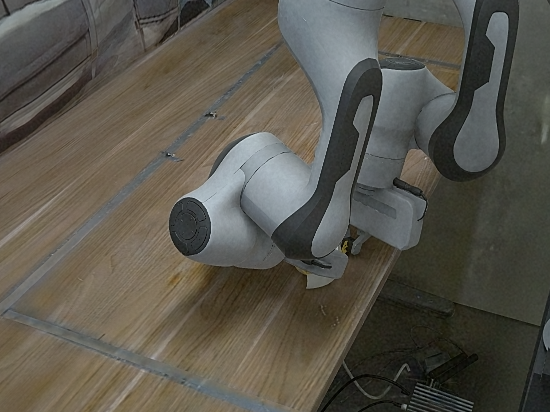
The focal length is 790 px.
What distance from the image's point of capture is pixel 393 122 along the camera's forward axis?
42.36 inches

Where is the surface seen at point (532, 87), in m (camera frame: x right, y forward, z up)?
(0.633, 1.918, 0.292)

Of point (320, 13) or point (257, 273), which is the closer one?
point (320, 13)

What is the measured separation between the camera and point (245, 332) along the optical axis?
1061 millimetres

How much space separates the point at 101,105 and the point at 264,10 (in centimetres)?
60.6

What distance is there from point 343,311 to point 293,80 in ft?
2.371

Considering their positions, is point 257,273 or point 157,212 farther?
point 157,212

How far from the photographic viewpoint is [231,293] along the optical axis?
1126 mm

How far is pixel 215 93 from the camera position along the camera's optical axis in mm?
1632

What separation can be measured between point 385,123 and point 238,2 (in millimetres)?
1091

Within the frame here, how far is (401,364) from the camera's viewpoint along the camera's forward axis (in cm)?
218.4

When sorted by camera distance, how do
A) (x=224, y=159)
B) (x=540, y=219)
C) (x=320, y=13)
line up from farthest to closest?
(x=540, y=219)
(x=224, y=159)
(x=320, y=13)

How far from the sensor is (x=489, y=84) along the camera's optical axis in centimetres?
100.7

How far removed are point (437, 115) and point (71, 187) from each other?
0.643 metres

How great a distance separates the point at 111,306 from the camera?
43.50 inches

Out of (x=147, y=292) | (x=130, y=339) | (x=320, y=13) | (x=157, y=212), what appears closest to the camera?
(x=320, y=13)

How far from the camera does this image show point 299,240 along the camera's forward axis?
89.4cm

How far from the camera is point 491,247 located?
2210 mm

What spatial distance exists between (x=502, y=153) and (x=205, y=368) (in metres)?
0.484

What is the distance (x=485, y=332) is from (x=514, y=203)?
41.7cm

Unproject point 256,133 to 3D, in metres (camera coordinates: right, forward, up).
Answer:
(-0.022, 0.960, 0.088)

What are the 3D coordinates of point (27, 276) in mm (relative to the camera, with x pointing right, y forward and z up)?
(-363, 1157, -104)

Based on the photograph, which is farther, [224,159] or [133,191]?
[133,191]
